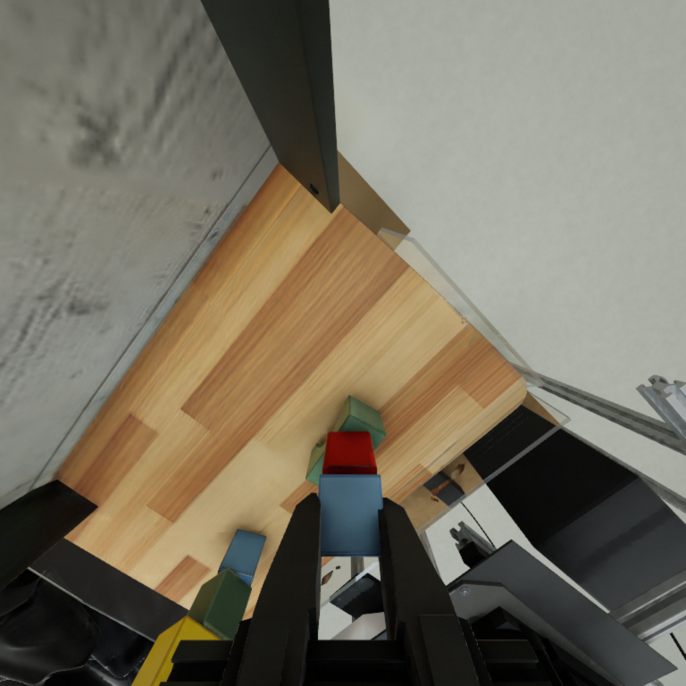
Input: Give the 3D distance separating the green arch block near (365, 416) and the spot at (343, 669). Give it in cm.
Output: 9.7 cm.
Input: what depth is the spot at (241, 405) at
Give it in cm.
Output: 16.7 cm.
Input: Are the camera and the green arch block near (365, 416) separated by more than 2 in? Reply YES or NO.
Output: YES.
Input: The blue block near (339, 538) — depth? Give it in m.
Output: 0.085 m.
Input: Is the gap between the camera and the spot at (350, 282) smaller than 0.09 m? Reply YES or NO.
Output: NO.
